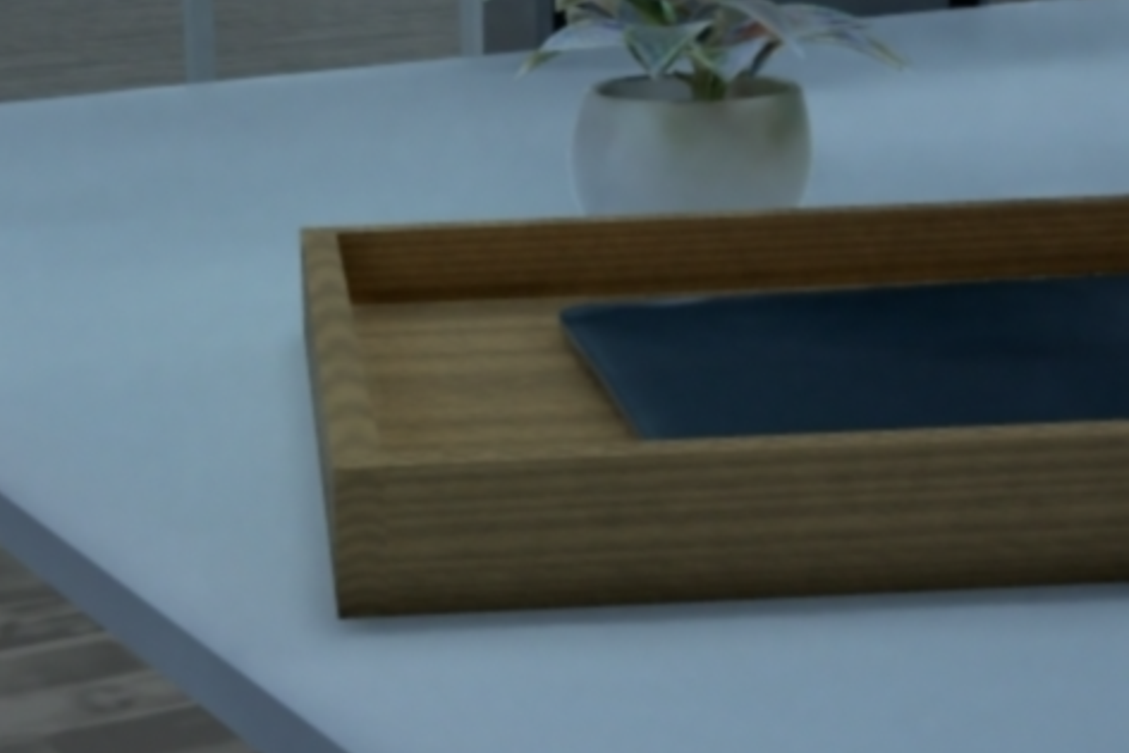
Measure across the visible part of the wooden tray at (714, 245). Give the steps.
Real size ≈ 1.8 cm
Opposite edges: (713, 210), (717, 288)
Size in the image = √((717 − 713)² + (288 − 210)²) = 78 px
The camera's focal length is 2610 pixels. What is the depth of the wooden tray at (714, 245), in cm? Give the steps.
Distance from the camera = focal length × real size ÷ size in the image = 2610 × 1.8 ÷ 78 = 60.2 cm
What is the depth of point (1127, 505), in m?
0.420
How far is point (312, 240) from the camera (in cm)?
59.1
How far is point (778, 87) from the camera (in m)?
0.693
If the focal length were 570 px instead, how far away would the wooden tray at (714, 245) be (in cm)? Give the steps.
Distance from the camera = focal length × real size ÷ size in the image = 570 × 1.8 ÷ 78 = 13.2 cm
